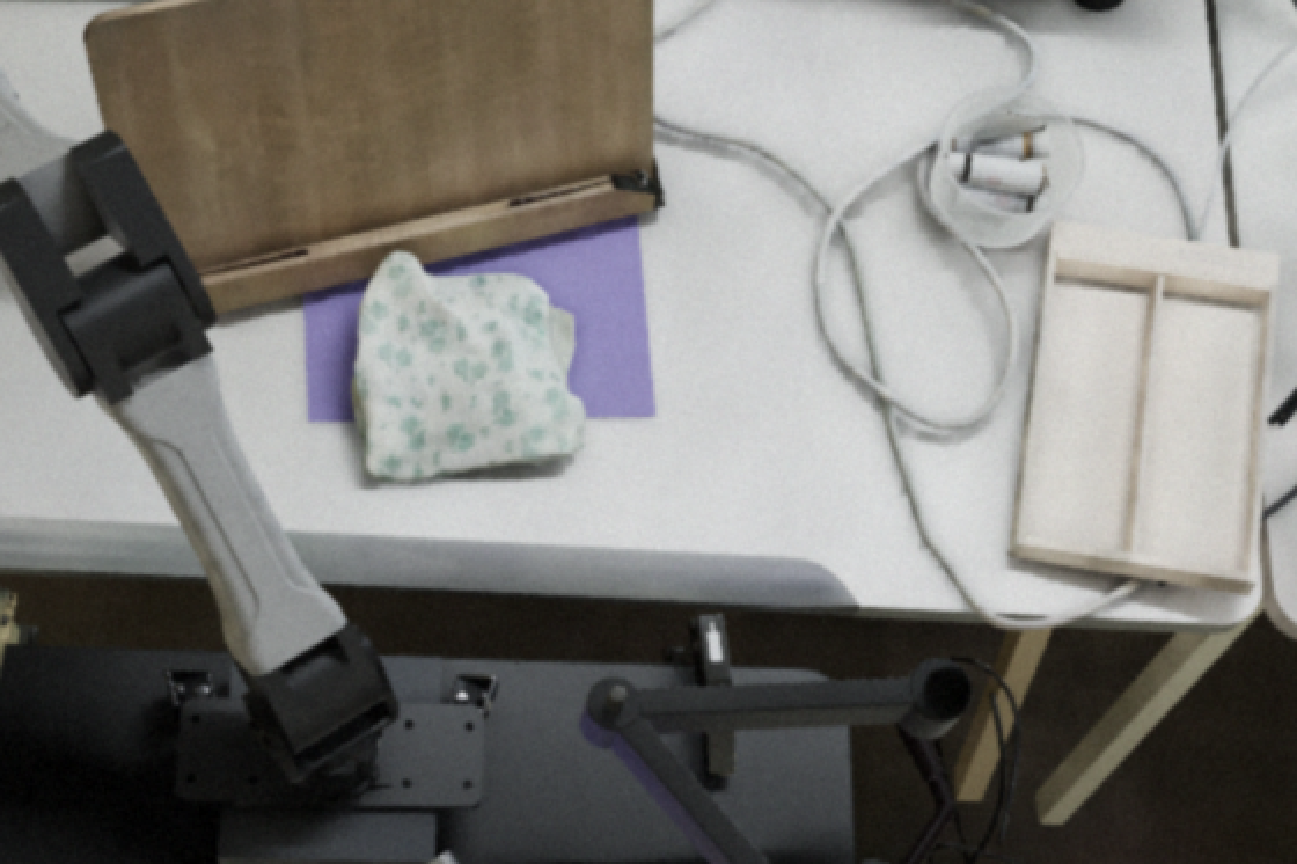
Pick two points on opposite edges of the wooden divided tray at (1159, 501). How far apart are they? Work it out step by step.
Real size ≈ 18.5 cm
Opposite edges: (1026, 393), (1266, 421)
Apparent size = √((1266 - 1026)² + (421 - 393)²) = 242 px
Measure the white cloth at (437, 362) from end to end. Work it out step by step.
Real size ≈ 17.2 cm
Opposite edges: (354, 372), (573, 346)
Apparent size = √((573 - 354)² + (372 - 346)²) = 221 px
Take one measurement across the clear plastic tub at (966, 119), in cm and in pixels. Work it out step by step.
Real size ≈ 12.4 cm
Opposite edges: (948, 219), (1056, 104)
Apparent size = √((1056 - 948)² + (219 - 104)²) = 158 px
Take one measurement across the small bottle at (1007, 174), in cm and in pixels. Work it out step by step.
Real size ≈ 6.4 cm
Opposite edges: (963, 167), (1044, 180)
Apparent size = √((1044 - 963)² + (180 - 167)²) = 82 px
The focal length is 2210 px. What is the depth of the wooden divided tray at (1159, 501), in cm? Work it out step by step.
Distance = focal length · real size / apparent size = 2210 · 18.5 / 242 = 168.9 cm
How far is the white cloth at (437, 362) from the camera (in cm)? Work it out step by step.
Distance = focal length · real size / apparent size = 2210 · 17.2 / 221 = 172.0 cm
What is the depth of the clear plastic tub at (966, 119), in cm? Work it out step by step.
Distance = focal length · real size / apparent size = 2210 · 12.4 / 158 = 173.4 cm
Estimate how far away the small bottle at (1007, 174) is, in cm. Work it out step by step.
Distance = focal length · real size / apparent size = 2210 · 6.4 / 82 = 172.5 cm
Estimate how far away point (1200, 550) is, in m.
1.672
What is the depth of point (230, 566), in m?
1.300
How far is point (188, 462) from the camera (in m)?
1.272
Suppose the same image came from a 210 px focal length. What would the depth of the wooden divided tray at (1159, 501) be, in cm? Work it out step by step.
Distance = focal length · real size / apparent size = 210 · 18.5 / 242 = 16.1 cm
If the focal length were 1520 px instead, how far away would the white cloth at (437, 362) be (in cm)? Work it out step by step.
Distance = focal length · real size / apparent size = 1520 · 17.2 / 221 = 118.3 cm
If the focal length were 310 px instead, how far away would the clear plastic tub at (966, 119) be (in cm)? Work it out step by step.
Distance = focal length · real size / apparent size = 310 · 12.4 / 158 = 24.3 cm
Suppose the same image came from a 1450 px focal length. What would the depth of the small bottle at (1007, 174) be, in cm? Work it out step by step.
Distance = focal length · real size / apparent size = 1450 · 6.4 / 82 = 113.2 cm
